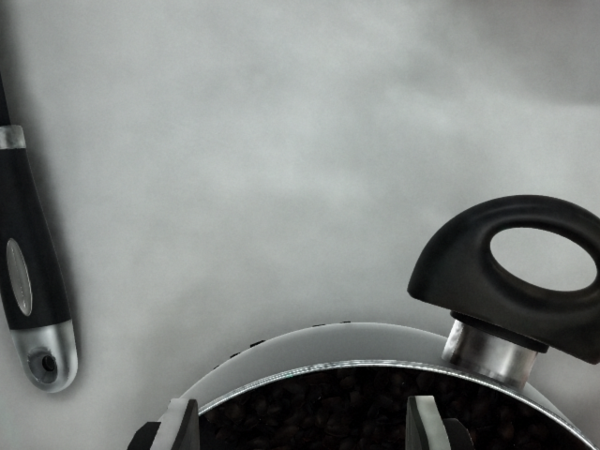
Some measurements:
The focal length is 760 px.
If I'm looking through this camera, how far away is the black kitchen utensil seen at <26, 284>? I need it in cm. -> 35.9 cm
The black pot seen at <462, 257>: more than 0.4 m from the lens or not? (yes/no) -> No
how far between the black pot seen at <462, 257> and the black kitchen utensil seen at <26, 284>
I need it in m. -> 0.207 m
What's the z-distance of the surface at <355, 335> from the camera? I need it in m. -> 0.319 m
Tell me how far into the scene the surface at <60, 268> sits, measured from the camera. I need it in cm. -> 38.5 cm
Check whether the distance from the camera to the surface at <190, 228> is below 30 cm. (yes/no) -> No
